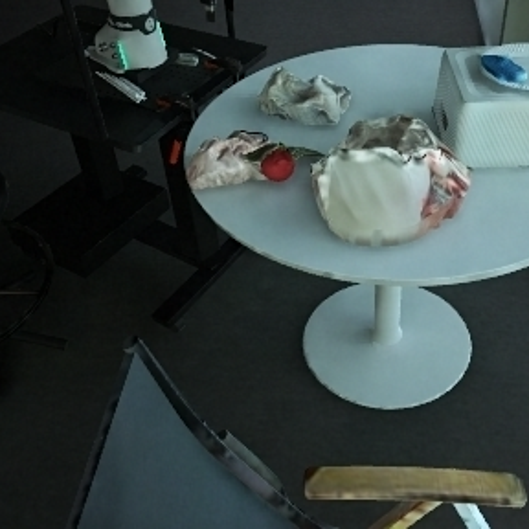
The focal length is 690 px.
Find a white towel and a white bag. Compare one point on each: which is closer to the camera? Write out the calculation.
White towel: pixel (298, 92), depth ~ 172.6 cm
White bag: pixel (360, 199), depth ~ 132.8 cm
Comparison: 132.8 < 172.6
Closer to the camera: white bag
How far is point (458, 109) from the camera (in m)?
1.477
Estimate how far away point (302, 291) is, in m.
2.352
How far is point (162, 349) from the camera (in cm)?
218.6
